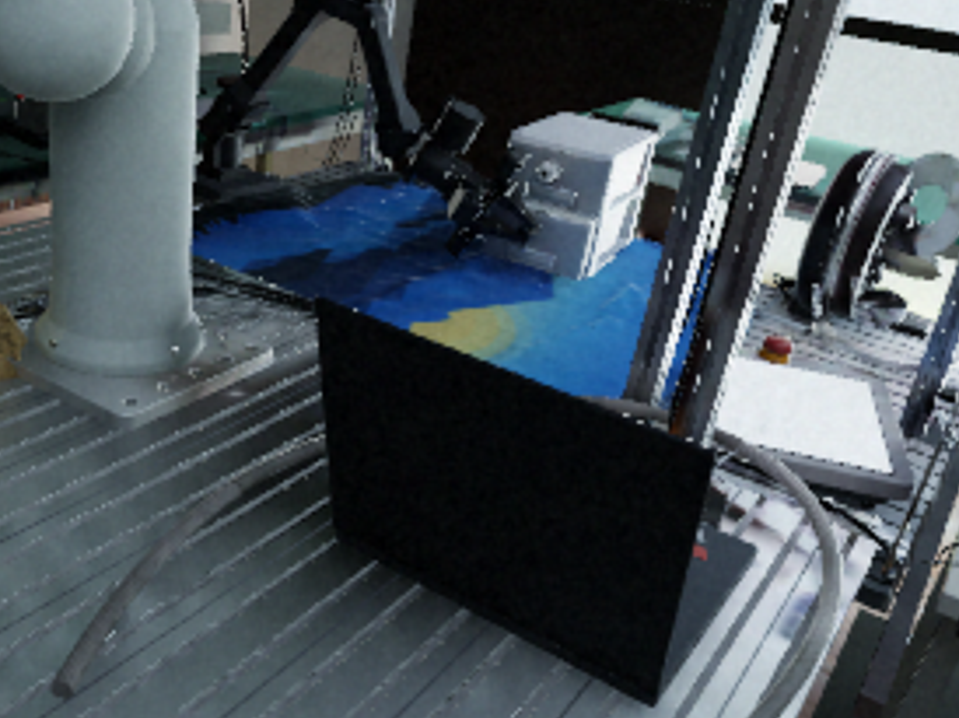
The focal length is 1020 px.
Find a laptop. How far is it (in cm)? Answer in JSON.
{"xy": [617, 604], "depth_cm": 63.6}
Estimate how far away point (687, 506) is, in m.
0.557
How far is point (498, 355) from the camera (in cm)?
132.1
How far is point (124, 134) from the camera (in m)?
0.891
